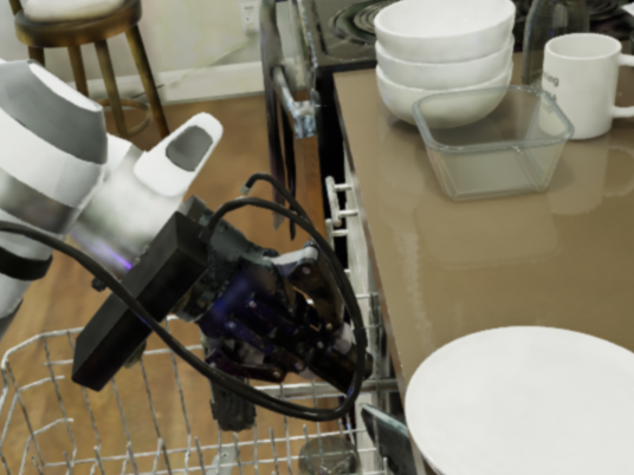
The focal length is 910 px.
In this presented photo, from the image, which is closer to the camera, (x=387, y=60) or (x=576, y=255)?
(x=576, y=255)

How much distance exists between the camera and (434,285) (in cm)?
87.9

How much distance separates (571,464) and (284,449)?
1.377m

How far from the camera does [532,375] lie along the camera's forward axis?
0.735 meters

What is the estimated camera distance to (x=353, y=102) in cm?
125.8

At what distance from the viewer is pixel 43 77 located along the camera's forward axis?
50.4 centimetres

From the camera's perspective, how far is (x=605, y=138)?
1111 mm

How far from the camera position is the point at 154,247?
0.537m

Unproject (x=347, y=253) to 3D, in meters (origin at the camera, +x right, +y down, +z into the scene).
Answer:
(0.048, 0.027, 1.520)

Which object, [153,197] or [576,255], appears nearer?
[153,197]

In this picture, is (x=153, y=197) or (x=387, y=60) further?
(x=387, y=60)

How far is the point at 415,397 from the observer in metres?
0.702

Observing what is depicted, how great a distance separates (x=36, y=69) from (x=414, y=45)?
638 mm

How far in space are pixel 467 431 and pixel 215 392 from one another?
526 mm

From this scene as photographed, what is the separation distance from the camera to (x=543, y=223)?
3.150 feet

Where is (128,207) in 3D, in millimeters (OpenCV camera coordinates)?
(-120, -19, 575)

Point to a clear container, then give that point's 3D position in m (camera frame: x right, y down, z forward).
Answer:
(528, 144), at (0.210, -0.092, 0.955)

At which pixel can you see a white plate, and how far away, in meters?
[493,434], 0.681 meters

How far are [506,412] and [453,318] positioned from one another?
148 millimetres
